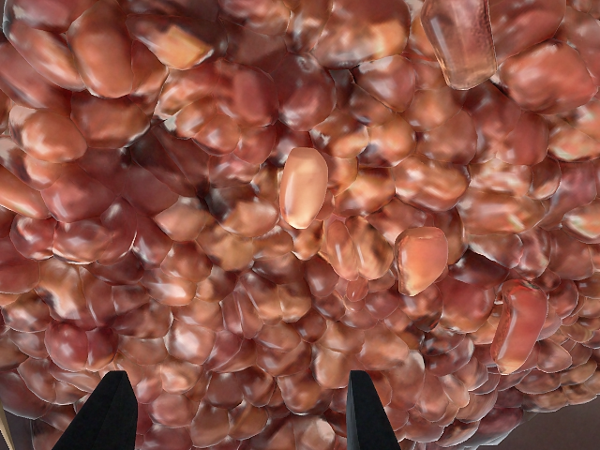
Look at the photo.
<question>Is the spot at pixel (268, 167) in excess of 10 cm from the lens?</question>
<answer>yep</answer>
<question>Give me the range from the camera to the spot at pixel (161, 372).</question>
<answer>27.1 cm or so.</answer>
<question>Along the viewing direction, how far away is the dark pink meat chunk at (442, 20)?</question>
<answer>Close to 20.5 cm.</answer>
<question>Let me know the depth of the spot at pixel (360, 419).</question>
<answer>Looks like 10.1 cm.</answer>
